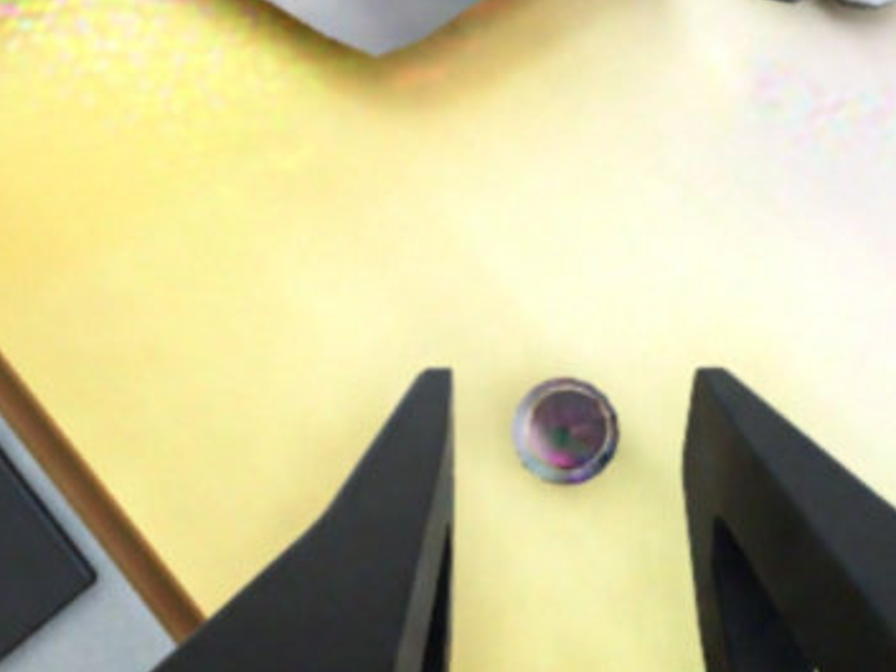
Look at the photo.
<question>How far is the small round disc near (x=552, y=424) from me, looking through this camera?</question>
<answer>12.9cm</answer>
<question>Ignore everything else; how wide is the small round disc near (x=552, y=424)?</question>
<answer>1.3cm</answer>
